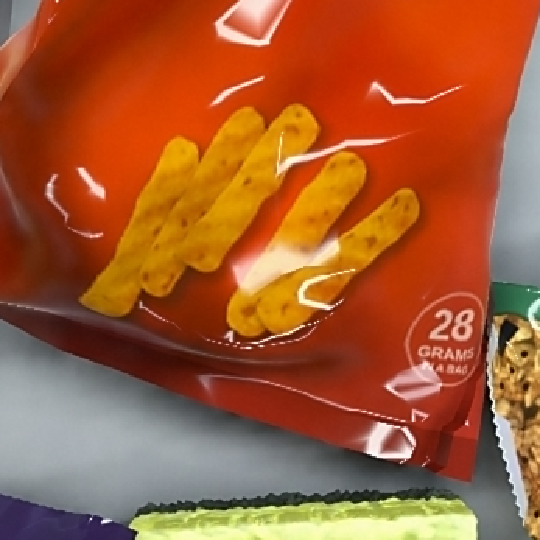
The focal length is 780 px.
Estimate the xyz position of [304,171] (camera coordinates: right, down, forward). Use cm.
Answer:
(0.5, -1.5, 12.5)

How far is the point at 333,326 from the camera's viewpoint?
0.13m

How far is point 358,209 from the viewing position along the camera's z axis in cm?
13.0

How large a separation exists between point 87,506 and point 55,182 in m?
0.09

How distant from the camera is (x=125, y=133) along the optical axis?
109 millimetres

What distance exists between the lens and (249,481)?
168 mm

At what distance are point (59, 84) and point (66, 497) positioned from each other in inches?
3.98

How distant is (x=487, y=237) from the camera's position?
14.3 centimetres

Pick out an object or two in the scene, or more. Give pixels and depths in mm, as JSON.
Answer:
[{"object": "red chip bag", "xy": [203, 11], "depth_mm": 114}]

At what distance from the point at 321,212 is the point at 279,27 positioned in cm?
2.8

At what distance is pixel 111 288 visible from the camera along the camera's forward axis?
11.6 cm

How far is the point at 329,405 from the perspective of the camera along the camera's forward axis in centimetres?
14.4

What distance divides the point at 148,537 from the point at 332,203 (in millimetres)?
74

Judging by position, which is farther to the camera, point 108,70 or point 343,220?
point 343,220

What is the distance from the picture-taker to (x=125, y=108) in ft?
0.36

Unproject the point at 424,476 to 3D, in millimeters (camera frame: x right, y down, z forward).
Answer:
(34, 45, 168)
